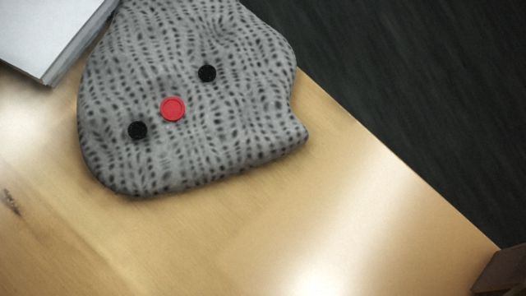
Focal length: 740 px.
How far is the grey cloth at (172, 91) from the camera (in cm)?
60.7
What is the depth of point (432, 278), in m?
0.590
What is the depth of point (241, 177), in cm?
60.8
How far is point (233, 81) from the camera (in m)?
0.608
